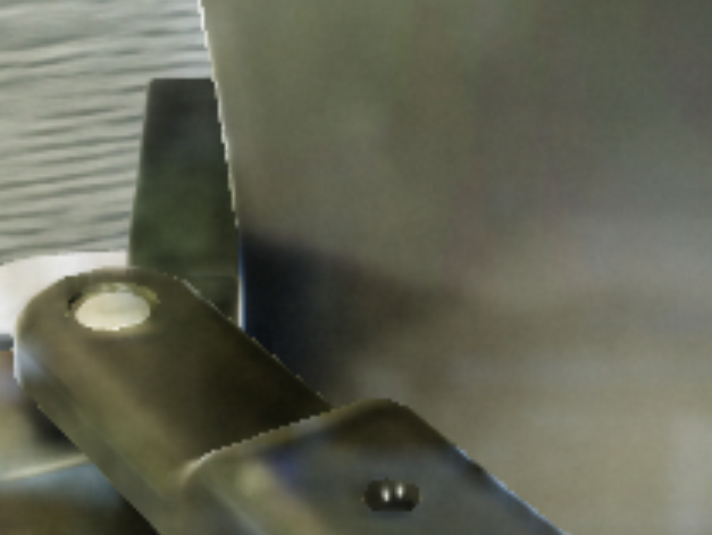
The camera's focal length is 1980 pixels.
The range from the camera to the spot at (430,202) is 13 centimeters.
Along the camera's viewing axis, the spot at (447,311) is 13 centimeters out.
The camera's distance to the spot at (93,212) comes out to 45 centimeters.
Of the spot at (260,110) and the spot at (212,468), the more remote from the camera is the spot at (260,110).
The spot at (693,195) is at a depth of 13 centimeters.
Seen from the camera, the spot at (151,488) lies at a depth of 10 centimeters.
